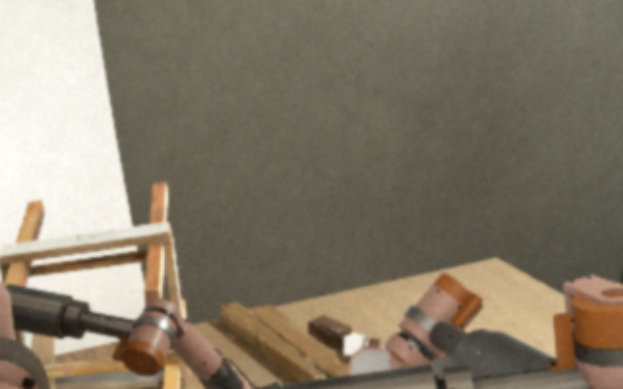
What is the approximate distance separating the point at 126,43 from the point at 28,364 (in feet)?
7.16

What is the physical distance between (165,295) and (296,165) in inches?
21.82

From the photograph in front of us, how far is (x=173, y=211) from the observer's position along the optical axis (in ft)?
10.90

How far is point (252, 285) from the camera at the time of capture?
352.3 cm

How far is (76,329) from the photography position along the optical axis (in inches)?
59.66

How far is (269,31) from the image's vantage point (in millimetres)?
3301

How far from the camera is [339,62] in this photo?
11.278 feet

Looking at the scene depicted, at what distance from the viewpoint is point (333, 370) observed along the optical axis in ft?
6.84

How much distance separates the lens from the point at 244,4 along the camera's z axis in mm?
3240

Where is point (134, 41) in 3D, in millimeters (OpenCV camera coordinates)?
(-478, -411, 3120)

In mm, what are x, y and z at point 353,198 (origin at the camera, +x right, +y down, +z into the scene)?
(130, 13, 3603)

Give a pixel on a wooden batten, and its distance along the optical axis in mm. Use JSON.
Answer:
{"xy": [246, 320], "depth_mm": 2246}

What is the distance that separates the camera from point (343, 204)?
359.3 centimetres

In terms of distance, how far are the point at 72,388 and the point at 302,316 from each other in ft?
1.71

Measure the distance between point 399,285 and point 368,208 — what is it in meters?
1.17
